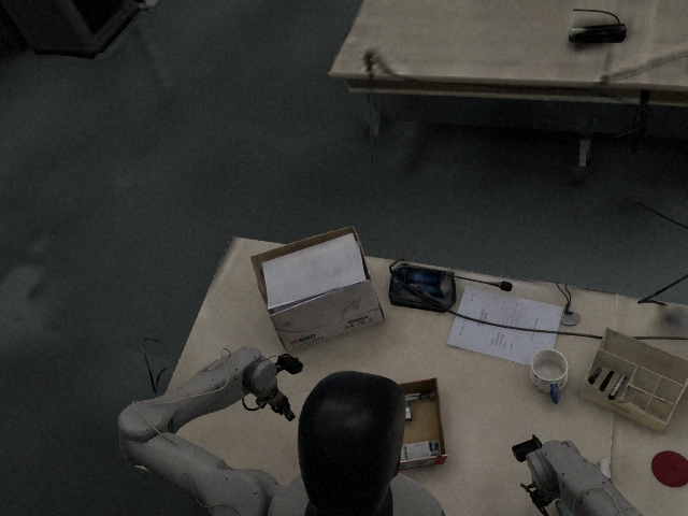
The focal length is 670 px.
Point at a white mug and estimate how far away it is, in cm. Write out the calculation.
Location: (550, 376)
Edge pixels: (546, 392), (550, 349)
Size in pixels = sqrt((550 - 546)**2 + (392 - 349)**2) = 43 px
Physical size ~ 11.7 cm
Distance from the camera = focal length * physical size / size in pixels = 670 * 11.7 / 43 = 182.3 cm
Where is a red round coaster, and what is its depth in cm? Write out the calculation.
Location: (676, 474)
Edge pixels: (669, 450), (669, 486)
Size in pixels = 486 - 450 = 36 px
Physical size ~ 9.1 cm
Distance from the camera = focal length * physical size / size in pixels = 670 * 9.1 / 36 = 169.4 cm
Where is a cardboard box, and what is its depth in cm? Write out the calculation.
Location: (311, 325)
Edge pixels: (301, 239), (333, 338)
Size in pixels = sqrt((333 - 301)**2 + (338 - 239)**2) = 104 px
Physical size ~ 32.3 cm
Distance from the camera = focal length * physical size / size in pixels = 670 * 32.3 / 104 = 208.1 cm
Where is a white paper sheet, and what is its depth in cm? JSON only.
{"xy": [460, 332], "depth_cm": 201.9}
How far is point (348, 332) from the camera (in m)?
2.108
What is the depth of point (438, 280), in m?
2.093
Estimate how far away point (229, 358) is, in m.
1.603
